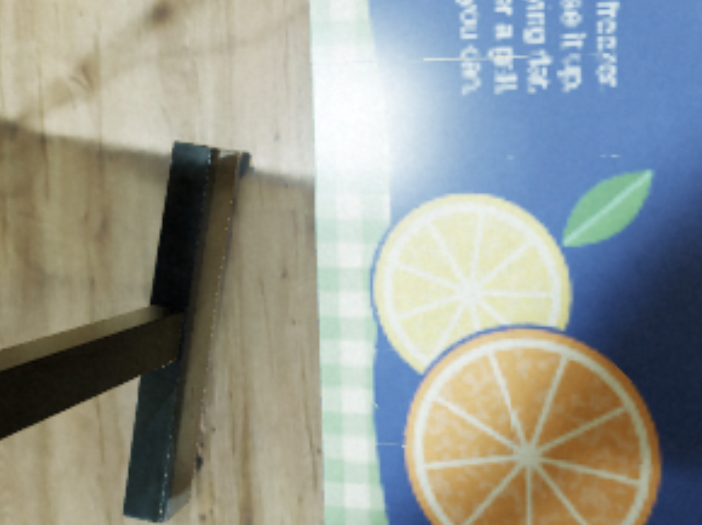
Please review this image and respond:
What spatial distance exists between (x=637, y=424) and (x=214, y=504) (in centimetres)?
122.8

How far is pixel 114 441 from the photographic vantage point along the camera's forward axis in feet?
4.157

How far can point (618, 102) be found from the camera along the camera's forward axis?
0.246 feet

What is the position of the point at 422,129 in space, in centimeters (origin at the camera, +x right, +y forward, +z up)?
(1.1, 8.6, 1.9)

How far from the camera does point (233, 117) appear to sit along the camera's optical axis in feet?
3.731

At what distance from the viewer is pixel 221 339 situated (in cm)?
118.5

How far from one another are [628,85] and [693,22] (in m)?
0.012

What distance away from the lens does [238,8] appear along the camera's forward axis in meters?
1.115

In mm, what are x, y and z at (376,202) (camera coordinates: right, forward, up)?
(5, 90, 9)

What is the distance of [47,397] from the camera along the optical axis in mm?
859

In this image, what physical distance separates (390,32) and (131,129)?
119.0cm

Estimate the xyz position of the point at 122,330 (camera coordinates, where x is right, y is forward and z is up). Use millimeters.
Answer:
(-288, 965, -83)

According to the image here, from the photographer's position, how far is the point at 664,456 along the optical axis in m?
0.079

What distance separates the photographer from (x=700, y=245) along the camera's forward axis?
73mm

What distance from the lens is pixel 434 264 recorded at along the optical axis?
88mm
